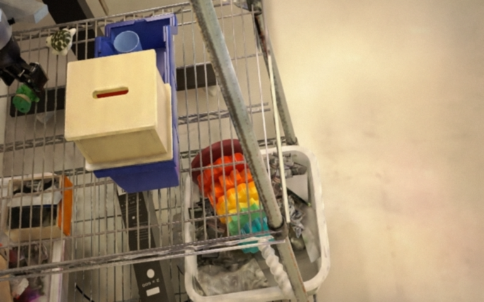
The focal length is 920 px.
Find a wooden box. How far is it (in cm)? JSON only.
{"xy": [133, 100], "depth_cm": 147.0}
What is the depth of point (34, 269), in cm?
165.3
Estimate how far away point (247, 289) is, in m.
2.048
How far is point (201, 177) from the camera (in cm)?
166.5
